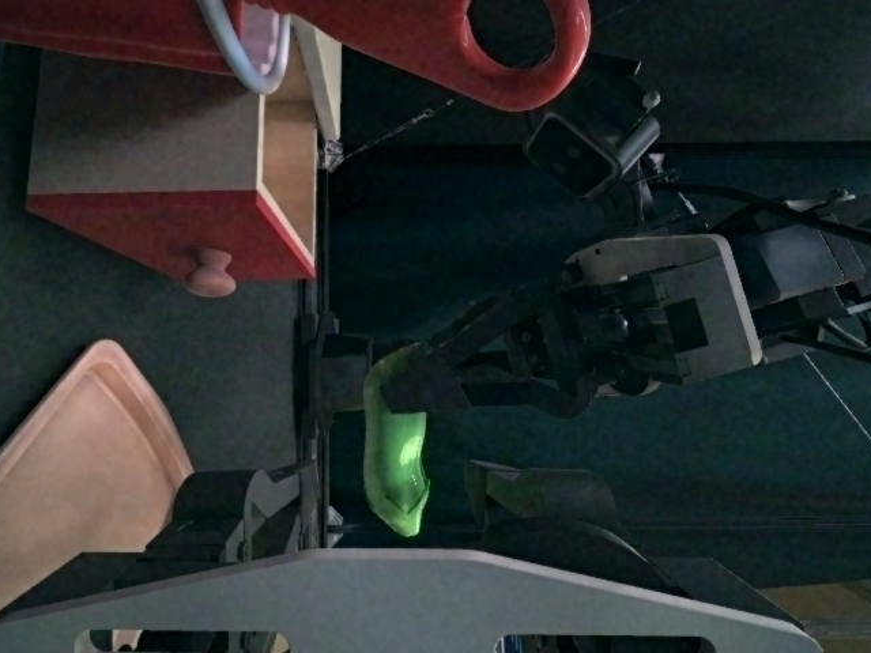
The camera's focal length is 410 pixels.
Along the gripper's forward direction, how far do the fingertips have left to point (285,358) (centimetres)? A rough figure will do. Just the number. 38
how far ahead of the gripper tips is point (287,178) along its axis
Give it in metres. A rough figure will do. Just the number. 0.08
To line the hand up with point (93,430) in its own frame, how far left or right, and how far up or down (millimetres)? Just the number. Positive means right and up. [-146, 18]
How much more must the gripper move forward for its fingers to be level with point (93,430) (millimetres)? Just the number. 13
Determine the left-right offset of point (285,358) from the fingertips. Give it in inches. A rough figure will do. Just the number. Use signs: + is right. -6
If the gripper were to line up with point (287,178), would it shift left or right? left
